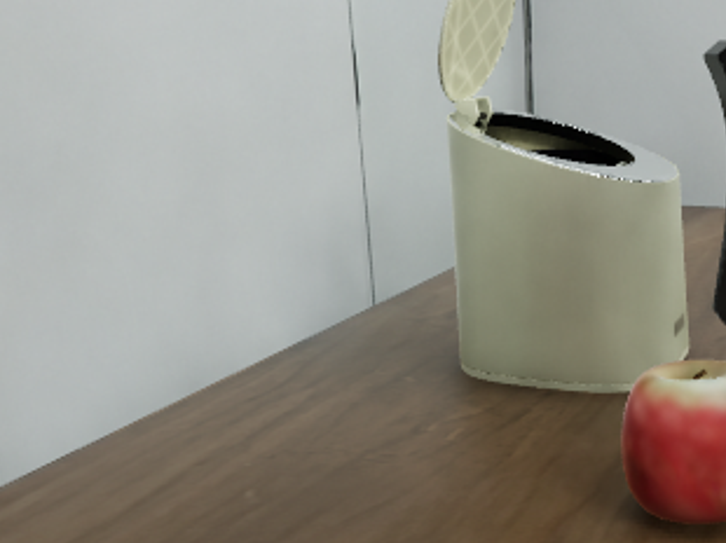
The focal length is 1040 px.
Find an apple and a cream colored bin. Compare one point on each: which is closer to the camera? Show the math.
Apple: at (710, 429), depth ≈ 41.9 cm
Cream colored bin: at (567, 284), depth ≈ 59.6 cm
Compare the depths: 41.9 < 59.6
Closer: apple
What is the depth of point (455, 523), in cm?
45.9
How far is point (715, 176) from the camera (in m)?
1.171
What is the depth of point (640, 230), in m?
0.594
